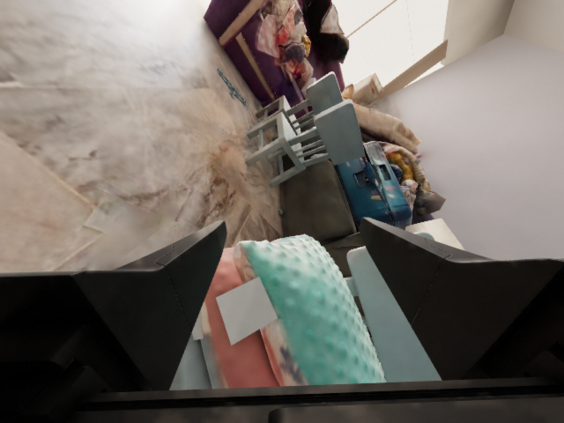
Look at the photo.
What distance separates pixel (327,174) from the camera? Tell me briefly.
Depth: 1.188 meters.

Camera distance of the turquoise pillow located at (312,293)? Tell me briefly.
It's roughly 0.207 meters from the lens.

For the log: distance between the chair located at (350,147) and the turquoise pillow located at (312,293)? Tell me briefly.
~0.982 meters

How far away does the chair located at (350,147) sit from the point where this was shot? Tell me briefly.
0.992 meters.

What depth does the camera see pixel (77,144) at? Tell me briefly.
Estimated at 0.412 meters.

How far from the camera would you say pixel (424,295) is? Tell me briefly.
The depth is 0.068 meters.

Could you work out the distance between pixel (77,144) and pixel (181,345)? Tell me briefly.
roughly 0.608 meters

